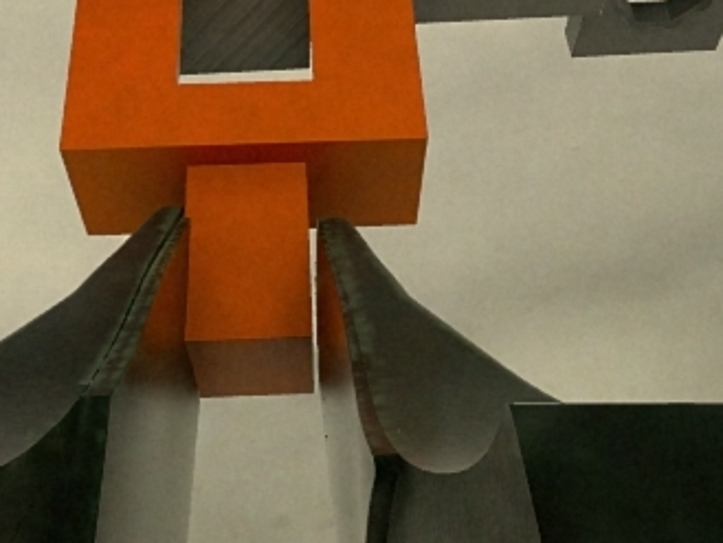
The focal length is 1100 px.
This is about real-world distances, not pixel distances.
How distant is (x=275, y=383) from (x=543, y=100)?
9.35 inches

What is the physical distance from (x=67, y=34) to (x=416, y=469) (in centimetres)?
31.7

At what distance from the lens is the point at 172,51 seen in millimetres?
149

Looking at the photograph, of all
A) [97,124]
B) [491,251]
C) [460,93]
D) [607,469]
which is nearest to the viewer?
[607,469]

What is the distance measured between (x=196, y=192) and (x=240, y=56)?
0.045m

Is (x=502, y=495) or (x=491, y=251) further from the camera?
(x=491, y=251)

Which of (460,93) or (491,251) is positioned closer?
(491,251)

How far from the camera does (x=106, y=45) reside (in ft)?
0.489

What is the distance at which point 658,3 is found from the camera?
0.203 metres

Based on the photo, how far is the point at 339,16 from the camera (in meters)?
0.153

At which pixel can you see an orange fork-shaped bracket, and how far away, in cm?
(203,141), 14.1 cm

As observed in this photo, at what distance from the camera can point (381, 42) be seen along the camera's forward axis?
0.495 ft

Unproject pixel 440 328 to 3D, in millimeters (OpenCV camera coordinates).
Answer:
(7, 5, 103)

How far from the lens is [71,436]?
0.276 feet

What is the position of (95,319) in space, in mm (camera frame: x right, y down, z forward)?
(-25, 5, 104)

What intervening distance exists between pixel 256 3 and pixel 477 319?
0.161 meters

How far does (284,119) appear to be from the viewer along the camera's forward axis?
0.470 ft

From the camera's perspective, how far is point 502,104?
355 millimetres
